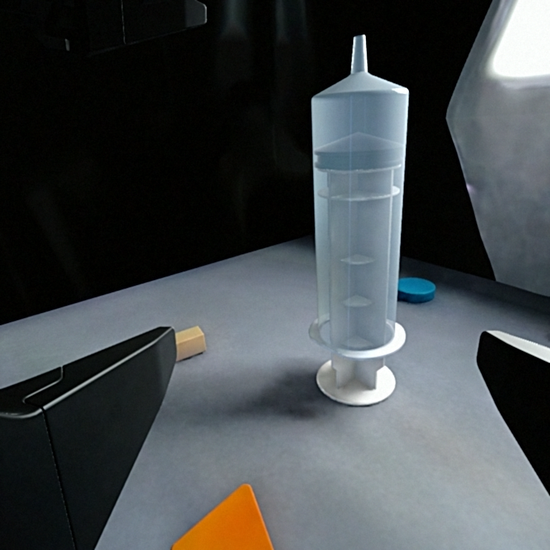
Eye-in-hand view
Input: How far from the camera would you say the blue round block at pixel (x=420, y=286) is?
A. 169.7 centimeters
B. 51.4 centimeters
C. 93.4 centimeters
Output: B.
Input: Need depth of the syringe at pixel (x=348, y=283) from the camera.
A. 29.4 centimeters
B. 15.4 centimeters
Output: A.
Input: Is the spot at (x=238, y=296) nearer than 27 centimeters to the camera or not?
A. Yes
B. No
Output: B.
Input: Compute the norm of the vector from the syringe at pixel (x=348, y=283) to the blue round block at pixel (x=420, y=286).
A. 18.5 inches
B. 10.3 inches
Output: B.
